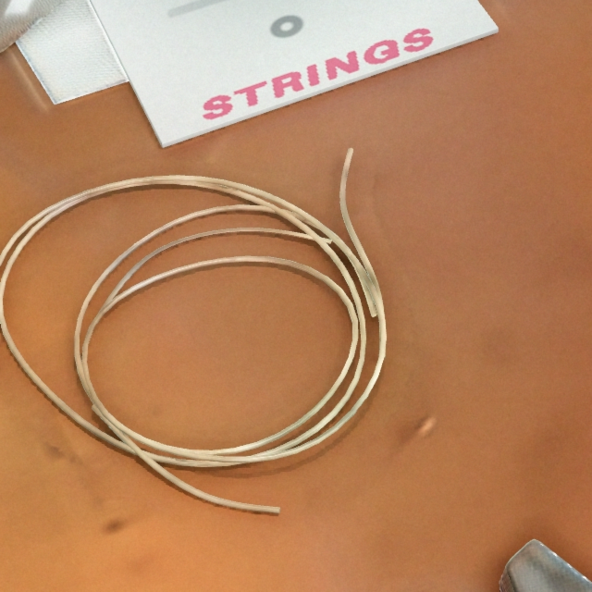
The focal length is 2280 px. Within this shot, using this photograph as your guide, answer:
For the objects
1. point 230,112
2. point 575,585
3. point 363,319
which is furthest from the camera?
point 230,112

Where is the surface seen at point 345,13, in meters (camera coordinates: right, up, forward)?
(0.014, 0.081, 0.654)

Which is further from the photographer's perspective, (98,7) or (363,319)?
(98,7)

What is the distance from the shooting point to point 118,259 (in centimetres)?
59.8

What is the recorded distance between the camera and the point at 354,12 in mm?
654

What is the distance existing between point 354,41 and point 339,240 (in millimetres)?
77

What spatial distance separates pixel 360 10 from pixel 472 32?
1.30 inches

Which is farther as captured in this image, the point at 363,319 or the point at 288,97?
the point at 288,97

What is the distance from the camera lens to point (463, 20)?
65.1 cm

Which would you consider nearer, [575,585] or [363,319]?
[575,585]

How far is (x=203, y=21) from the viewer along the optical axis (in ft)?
2.14

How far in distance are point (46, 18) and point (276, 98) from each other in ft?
0.25

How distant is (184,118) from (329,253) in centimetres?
6.5

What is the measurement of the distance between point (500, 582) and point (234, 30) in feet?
0.65

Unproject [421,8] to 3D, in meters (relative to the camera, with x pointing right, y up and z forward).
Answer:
(0.036, 0.082, 0.654)

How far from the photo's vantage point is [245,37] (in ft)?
2.13

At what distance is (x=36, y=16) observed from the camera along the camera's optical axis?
65.7 centimetres

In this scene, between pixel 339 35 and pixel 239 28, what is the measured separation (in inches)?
1.13

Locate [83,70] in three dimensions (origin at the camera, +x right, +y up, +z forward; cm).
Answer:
(-6.0, 6.4, 64.5)

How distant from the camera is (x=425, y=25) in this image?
2.132 feet

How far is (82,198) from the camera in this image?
24.08 inches

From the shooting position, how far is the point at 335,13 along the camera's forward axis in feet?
2.15

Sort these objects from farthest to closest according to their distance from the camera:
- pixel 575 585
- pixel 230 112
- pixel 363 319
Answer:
pixel 230 112, pixel 363 319, pixel 575 585
